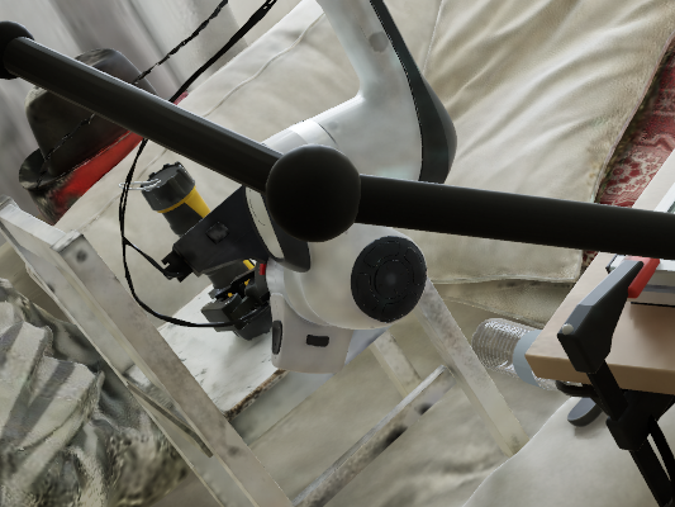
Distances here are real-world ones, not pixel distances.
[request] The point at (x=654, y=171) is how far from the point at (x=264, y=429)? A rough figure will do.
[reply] 2 feet.
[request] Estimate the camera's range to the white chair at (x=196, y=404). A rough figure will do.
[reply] 5 feet.
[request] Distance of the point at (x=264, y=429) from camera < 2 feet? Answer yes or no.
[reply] No.
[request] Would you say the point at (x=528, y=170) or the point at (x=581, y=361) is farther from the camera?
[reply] The point at (x=528, y=170).
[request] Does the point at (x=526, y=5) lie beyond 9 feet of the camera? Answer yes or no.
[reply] No.
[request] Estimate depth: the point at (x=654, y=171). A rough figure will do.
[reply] 6 feet.
